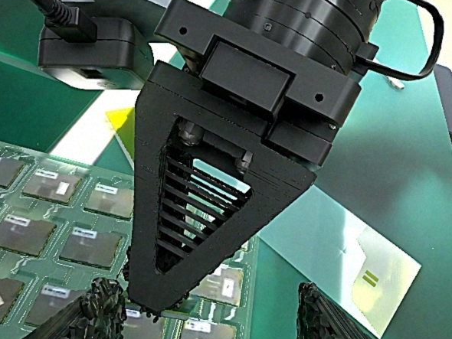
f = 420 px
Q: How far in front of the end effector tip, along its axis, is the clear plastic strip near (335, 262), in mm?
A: 166 mm
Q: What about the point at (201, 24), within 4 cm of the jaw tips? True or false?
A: False
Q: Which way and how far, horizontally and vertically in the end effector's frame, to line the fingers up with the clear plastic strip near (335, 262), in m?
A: Right by 0.079 m, down by 0.120 m
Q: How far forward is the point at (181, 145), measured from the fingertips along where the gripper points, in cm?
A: 6.3 cm
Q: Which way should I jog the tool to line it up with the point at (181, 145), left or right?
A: Left
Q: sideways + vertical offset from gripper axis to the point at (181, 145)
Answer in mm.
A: Left by 13 mm, up by 14 mm
